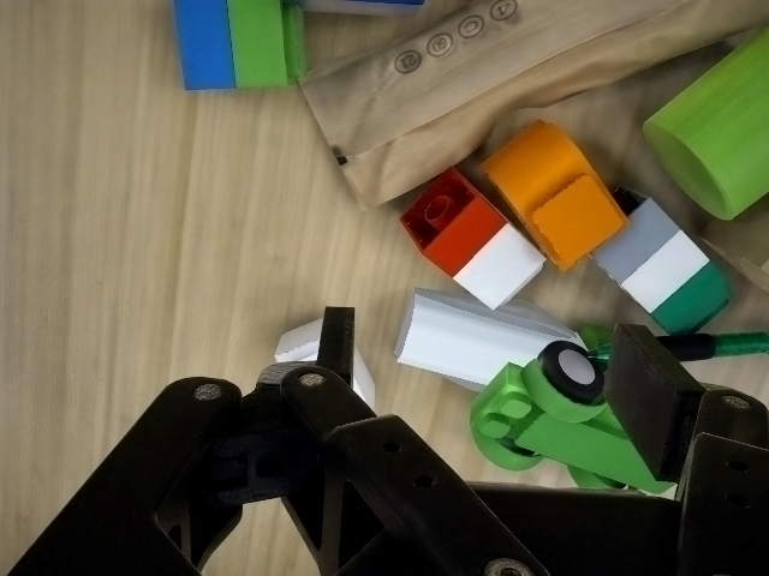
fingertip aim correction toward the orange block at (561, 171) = Right by 41 mm, up by 30 mm
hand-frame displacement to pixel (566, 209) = Right by 43 mm, up by 16 mm, forward by 82 mm
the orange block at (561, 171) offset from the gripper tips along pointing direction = 87 mm
